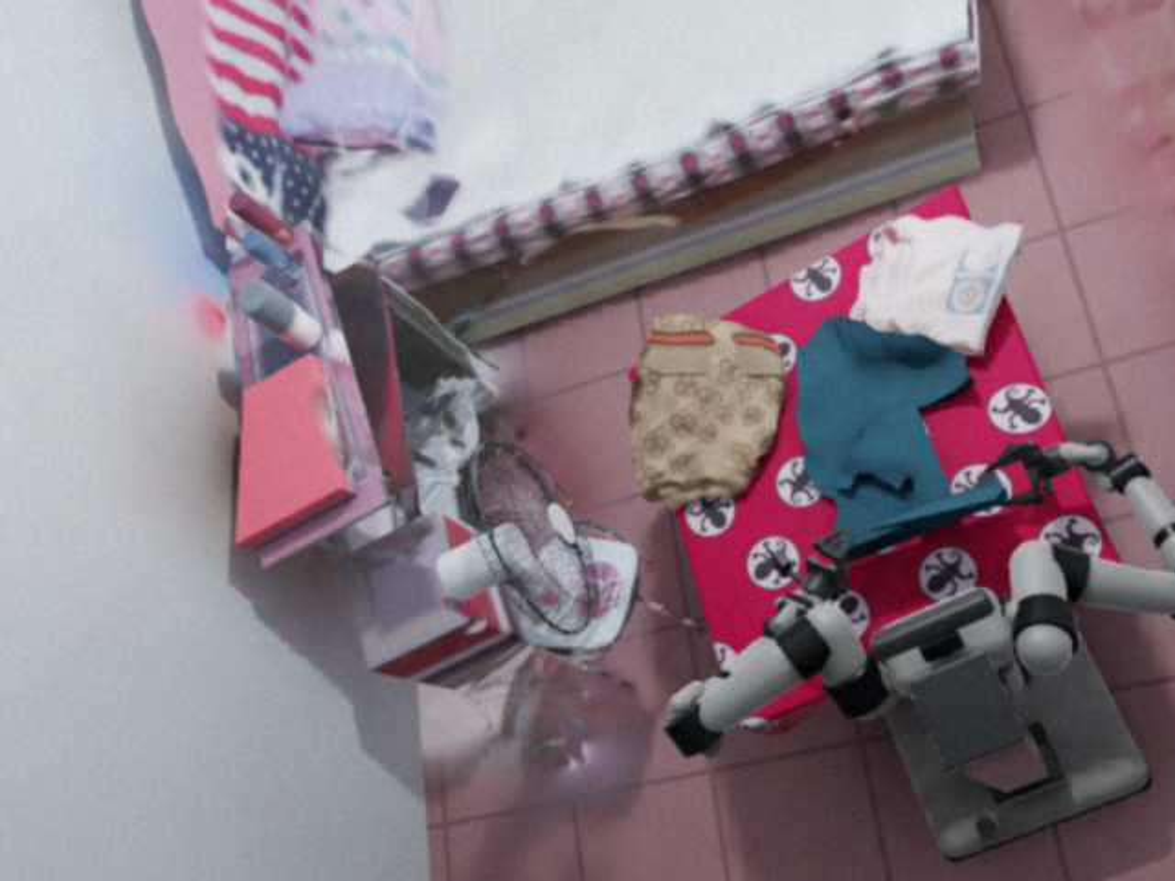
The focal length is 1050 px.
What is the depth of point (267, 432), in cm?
244.8
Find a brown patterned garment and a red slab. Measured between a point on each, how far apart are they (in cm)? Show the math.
Brown patterned garment: pixel (713, 446), depth ≈ 231.5 cm
Red slab: pixel (305, 434), depth ≈ 240.4 cm
Offset across the image ≈ 93.3 cm
Depth offset = 240.4 - 231.5 = 8.9 cm
Distance = √(offset across the image² + depth offset²) = √(93.3² + 8.9²) = 93.7 cm
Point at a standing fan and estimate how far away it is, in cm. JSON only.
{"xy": [601, 579], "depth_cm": 240.9}
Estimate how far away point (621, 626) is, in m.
2.39
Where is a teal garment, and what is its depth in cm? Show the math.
Position in the image: (858, 432)
Edges: (806, 452), (961, 392)
Size in the image = √((961 - 806)² + (452 - 392)²) = 166 px
Real size ≈ 34.5 cm
Depth = focal length · real size / size in the image = 1050 · 34.5 / 166 = 218.2 cm
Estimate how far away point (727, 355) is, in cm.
234.2
